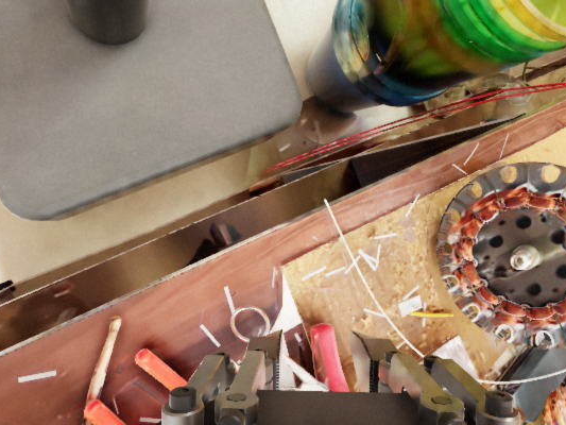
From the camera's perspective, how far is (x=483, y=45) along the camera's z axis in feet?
2.15

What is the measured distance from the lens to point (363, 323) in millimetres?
350

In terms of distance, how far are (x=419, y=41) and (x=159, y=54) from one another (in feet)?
1.48

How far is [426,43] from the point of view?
0.71 m

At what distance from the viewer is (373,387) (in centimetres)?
16.7

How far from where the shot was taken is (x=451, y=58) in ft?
2.32

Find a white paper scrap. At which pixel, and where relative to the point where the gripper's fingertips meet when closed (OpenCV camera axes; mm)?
[291,317], offset (-10, 14, 105)

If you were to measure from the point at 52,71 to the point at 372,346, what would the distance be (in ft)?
2.58

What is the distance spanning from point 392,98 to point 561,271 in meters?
0.65

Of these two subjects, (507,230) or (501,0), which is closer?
(507,230)

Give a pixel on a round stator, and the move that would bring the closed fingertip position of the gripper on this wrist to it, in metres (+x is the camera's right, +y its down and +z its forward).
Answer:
[534, 277], offset (0.160, -0.016, 0.089)

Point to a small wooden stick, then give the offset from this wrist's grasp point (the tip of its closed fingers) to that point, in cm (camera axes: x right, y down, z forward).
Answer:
(104, 364), offset (-12.8, 3.4, 6.5)

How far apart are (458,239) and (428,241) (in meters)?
0.03

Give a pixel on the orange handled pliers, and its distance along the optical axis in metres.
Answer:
[169, 380], 0.296 metres

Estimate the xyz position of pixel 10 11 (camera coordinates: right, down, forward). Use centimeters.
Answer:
(-44.3, -32.7, 76.4)

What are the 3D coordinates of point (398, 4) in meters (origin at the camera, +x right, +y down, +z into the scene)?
(0.183, -0.327, 0.716)

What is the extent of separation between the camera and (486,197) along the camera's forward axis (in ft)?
1.09

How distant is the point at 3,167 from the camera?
757 millimetres

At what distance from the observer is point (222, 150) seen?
870 millimetres

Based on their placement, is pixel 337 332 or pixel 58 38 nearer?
pixel 337 332

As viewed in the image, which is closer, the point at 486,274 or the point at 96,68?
the point at 486,274
